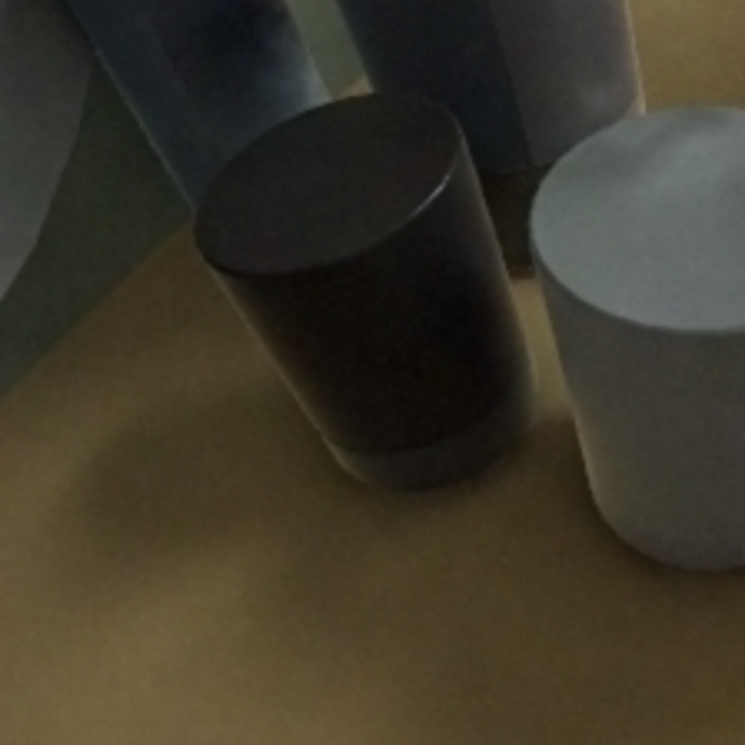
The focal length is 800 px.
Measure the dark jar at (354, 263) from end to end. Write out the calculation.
Physical size ≈ 10.0 cm
Opposite edges: (303, 110), (429, 488)
Size in the image = √((429 - 303)² + (488 - 110)²) = 398 px
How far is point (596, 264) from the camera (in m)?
0.125
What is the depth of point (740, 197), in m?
0.124
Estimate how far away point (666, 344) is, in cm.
11.4
